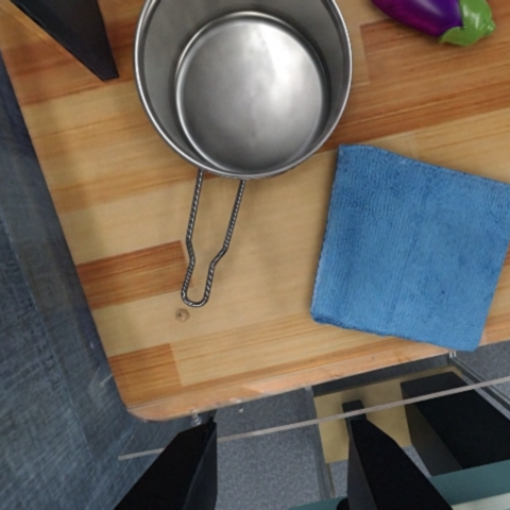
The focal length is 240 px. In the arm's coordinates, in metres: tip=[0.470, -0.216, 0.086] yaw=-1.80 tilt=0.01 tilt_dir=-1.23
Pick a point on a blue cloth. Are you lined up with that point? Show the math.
Blue cloth: at (389, 266)
Spot straight below the gripper: (284, 333)
Offset right in the image ≈ 0.063 m
Offset up in the image ≈ 0.044 m
Image right, in the arm's axes = (cos(yaw), sin(yaw)) = (cos(-1.80), sin(-1.80)) = (-0.227, -0.974)
Image up, in the arm's axes = (-sin(yaw), cos(yaw)) = (0.974, -0.227)
Move = offset right × image right + offset up × image up = 0.063 × (-0.227, -0.974) + 0.044 × (0.974, -0.227) = (0.029, -0.071) m
Goal = tip + move = (0.470, -0.216) + (0.029, -0.071) = (0.499, -0.287) m
Length of the move = √(0.029² + (-0.071)²) = 0.077 m
Lined up (within 0.02 m)? 0.077 ≥ 0.02, so no
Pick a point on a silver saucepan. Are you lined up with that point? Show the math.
Silver saucepan: at (224, 65)
Spot straight below the gripper: (284, 333)
Offset right in the image ≈ -0.032 m
Offset up in the image ≈ 0.156 m
Image right, in the arm's axes = (cos(yaw), sin(yaw)) = (cos(-1.80), sin(-1.80)) = (-0.227, -0.974)
Image up, in the arm's axes = (-sin(yaw), cos(yaw)) = (0.974, -0.227)
Move = offset right × image right + offset up × image up = -0.032 × (-0.227, -0.974) + 0.156 × (0.974, -0.227) = (0.159, -0.004) m
Goal = tip + move = (0.470, -0.216) + (0.159, -0.004) = (0.629, -0.220) m
Length of the move = √(0.159² + (-0.004)²) = 0.159 m
Lined up (within 0.02 m)? 0.159 ≥ 0.02, so no
